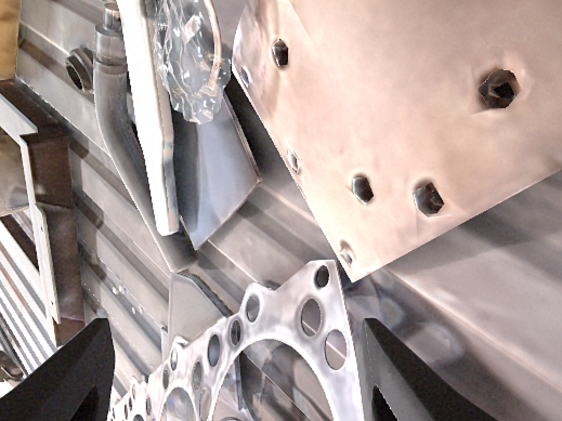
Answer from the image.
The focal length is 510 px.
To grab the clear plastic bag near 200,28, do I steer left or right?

Left.

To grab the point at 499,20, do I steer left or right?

Right.

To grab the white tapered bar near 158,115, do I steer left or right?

Left.

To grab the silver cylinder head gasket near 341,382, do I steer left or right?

Right.

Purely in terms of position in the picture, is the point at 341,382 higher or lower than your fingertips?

The point at 341,382 is lower in the picture.

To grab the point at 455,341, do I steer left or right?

Right.

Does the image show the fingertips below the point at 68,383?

No.

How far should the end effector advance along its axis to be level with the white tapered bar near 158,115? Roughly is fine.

I'd say 28 cm.

